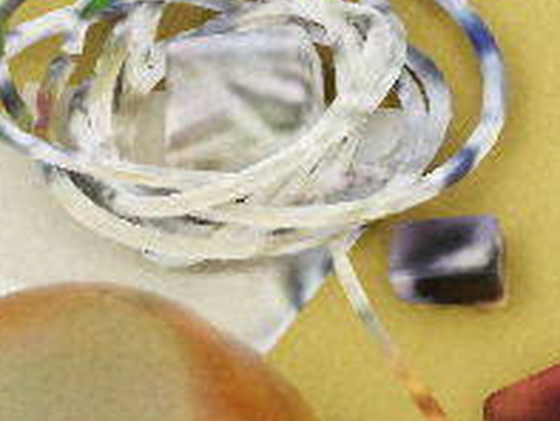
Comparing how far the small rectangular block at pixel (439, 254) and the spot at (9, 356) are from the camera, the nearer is the spot at (9, 356).
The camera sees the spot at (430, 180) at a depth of 21 inches.
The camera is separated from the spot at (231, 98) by 22 inches.
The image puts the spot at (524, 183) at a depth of 21 inches.
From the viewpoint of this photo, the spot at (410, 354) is 20 inches away.
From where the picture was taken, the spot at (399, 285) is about 20 inches away.
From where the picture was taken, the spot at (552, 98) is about 22 inches away.
